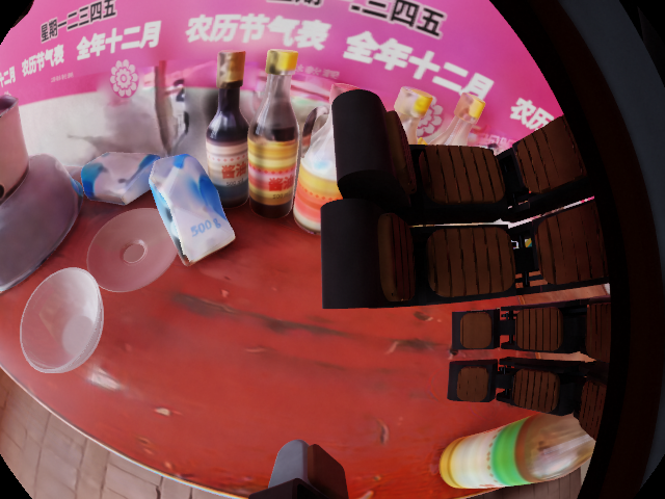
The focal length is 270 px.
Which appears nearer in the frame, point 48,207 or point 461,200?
point 461,200

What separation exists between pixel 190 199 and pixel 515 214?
1.133ft

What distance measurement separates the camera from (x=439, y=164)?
0.218ft

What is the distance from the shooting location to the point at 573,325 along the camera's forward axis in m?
0.072

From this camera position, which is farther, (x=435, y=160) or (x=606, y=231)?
(x=435, y=160)

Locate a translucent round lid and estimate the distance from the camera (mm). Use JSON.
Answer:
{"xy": [118, 246], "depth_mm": 301}

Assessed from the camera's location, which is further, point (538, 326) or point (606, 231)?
point (538, 326)

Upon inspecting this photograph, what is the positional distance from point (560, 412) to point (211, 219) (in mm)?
373

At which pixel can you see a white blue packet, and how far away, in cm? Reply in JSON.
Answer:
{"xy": [187, 226], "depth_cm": 29.9}

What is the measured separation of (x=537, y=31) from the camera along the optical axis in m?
0.016

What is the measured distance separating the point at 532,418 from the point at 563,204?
0.622 ft

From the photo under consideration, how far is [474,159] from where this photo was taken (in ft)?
0.220

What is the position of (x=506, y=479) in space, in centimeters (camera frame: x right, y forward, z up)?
(14.1, 12.7, -18.6)

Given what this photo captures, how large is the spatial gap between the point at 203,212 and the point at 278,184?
11.1 centimetres

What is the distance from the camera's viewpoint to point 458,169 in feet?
0.216

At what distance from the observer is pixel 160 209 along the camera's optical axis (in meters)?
0.294

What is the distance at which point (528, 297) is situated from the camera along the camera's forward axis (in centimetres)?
43.0

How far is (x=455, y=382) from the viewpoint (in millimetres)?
112

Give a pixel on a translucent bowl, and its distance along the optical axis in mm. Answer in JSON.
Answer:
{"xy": [67, 340], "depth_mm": 203}

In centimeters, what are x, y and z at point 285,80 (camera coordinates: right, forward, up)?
(-5.6, 27.0, 19.8)
